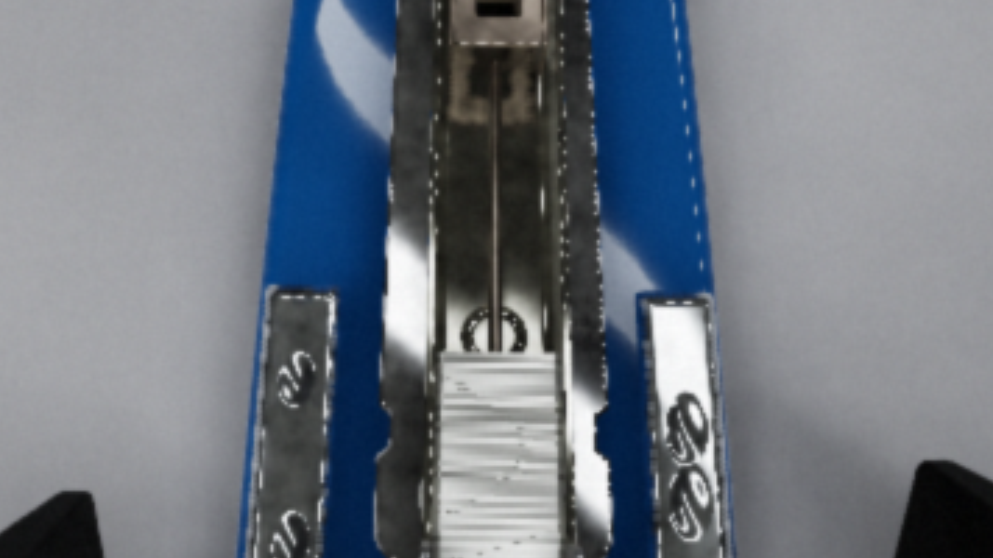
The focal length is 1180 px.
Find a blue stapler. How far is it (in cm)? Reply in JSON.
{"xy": [531, 54], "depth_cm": 14.1}
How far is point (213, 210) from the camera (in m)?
0.159
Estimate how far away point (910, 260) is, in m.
0.157
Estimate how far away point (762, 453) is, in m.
0.149
